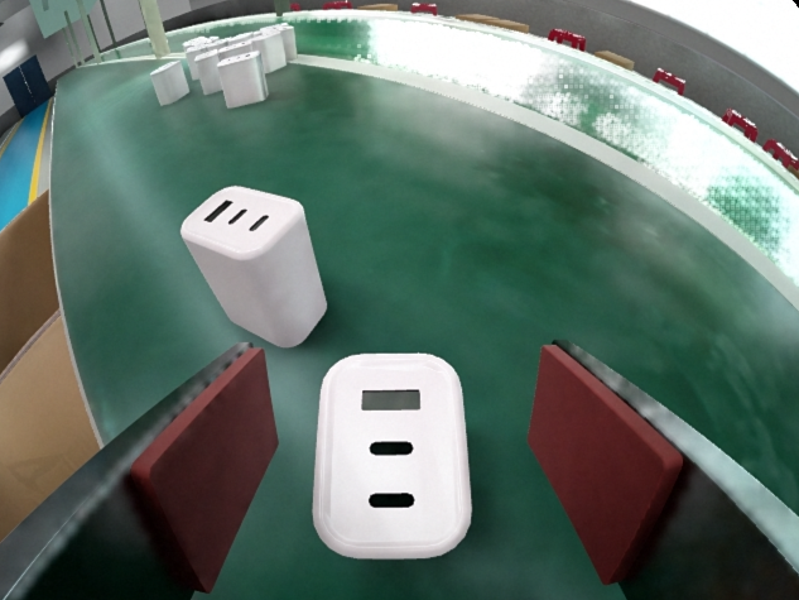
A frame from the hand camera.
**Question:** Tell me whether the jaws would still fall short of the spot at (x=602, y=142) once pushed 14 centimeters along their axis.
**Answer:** yes

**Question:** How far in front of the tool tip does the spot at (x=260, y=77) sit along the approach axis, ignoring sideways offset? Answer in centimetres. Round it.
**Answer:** 28

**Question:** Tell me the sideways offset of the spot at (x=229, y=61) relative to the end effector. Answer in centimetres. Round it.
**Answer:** left: 16

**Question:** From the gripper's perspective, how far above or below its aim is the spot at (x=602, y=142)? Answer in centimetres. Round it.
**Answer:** up: 12

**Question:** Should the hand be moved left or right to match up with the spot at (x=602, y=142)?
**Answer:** right

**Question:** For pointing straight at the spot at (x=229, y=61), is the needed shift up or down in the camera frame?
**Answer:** up

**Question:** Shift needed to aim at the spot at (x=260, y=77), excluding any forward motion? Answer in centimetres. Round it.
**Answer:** left: 13 / up: 20

